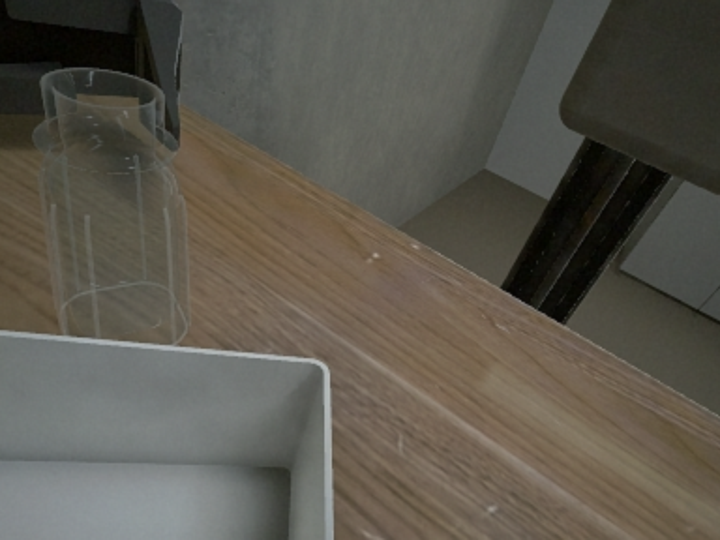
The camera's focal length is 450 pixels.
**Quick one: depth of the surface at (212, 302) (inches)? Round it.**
8 inches

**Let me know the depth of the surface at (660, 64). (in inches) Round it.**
13 inches

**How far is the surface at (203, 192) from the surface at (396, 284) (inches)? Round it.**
5 inches

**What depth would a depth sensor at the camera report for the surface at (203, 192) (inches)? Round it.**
11 inches

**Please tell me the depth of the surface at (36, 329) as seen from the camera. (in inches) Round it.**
7 inches

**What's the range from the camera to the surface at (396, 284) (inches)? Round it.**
10 inches

